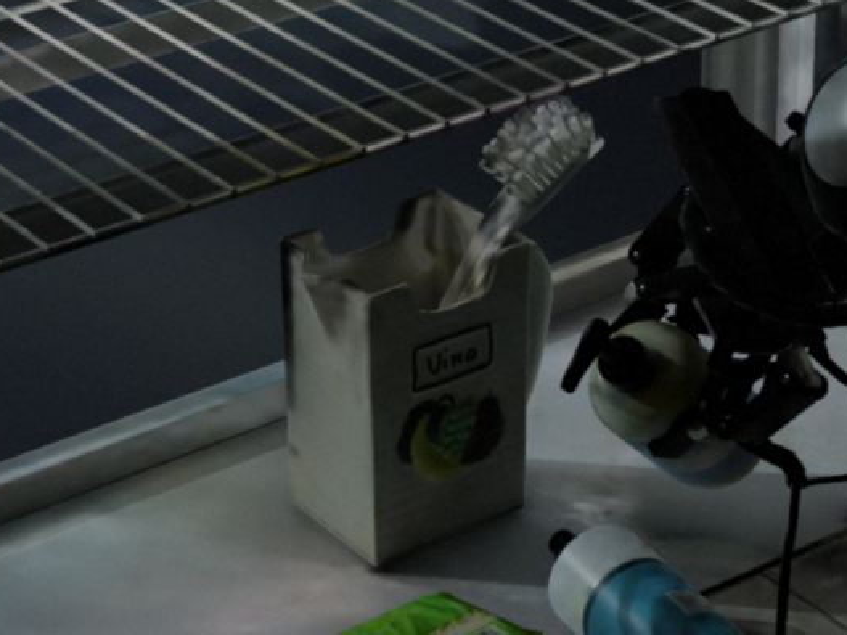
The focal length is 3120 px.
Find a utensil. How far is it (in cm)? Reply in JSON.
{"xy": [542, 139], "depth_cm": 175.7}
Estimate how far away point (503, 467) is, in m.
1.828
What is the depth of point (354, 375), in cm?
175.0
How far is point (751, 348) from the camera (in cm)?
162.5
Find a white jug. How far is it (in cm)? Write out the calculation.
Position in the image: (367, 385)
Edge pixels: (413, 194), (428, 544)
Span in the image = sqrt((428 - 413)^2 + (544 - 194)^2) = 350 px
Real span: about 20.4 cm
Depth = focal length * real span / span in the image = 3120 * 20.4 / 350 = 181.9 cm
